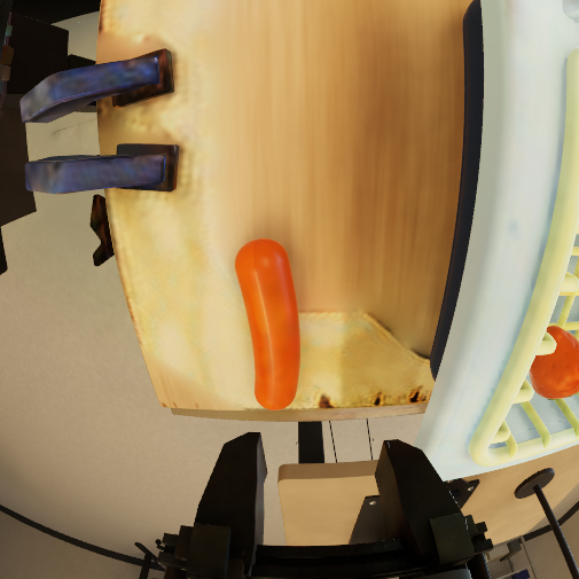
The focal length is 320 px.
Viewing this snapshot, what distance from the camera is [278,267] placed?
15.2 centimetres

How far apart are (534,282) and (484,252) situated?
24 millimetres

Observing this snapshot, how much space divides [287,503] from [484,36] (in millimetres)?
431

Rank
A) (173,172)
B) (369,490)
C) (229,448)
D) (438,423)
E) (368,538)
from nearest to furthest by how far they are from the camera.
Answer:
(229,448)
(438,423)
(173,172)
(369,490)
(368,538)

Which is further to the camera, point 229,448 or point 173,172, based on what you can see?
point 173,172

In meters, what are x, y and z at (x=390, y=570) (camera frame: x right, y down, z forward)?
(0.027, 0.076, 0.060)

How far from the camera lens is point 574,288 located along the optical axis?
77 mm

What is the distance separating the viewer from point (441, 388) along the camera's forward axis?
11.2 cm

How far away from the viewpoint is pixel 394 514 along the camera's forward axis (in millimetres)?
79

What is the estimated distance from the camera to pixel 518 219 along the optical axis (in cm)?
7.7

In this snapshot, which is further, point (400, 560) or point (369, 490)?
point (369, 490)

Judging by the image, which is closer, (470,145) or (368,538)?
(470,145)

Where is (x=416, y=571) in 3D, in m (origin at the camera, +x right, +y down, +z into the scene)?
(0.037, 0.082, 0.062)

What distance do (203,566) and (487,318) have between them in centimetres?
11.3

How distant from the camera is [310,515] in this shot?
1.120 ft

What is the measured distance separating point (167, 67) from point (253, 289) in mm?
121

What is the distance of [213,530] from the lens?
68 millimetres

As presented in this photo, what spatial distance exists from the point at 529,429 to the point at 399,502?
114 millimetres

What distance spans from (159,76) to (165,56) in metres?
0.011

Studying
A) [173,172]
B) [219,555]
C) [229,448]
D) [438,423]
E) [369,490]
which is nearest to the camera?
[219,555]

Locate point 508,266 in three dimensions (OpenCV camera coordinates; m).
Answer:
(0.068, -0.008, 0.084)

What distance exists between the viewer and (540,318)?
0.083m

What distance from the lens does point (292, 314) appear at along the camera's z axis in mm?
165
